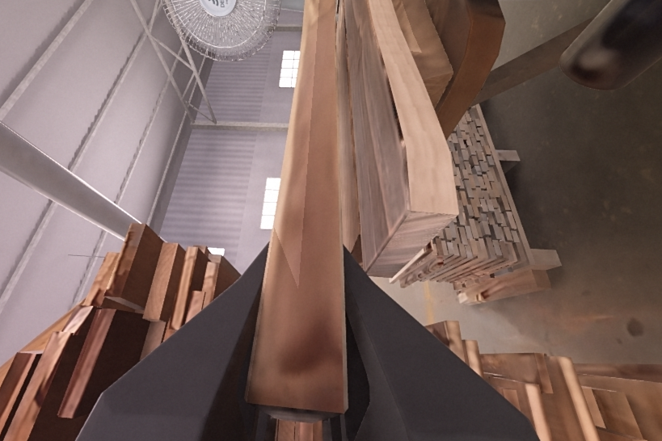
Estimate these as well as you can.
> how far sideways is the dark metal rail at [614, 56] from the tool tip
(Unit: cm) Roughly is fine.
Right 12 cm.
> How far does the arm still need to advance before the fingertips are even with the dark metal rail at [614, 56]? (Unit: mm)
Roughly 46 mm.
